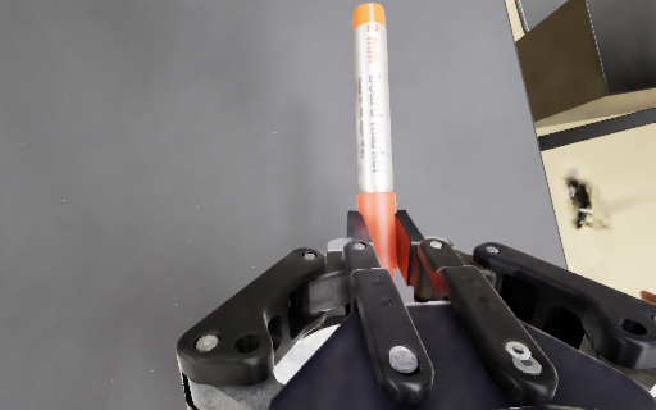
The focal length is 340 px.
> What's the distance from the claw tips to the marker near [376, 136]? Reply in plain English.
The marker near [376, 136] is located 46 mm from the end effector's fingertips.
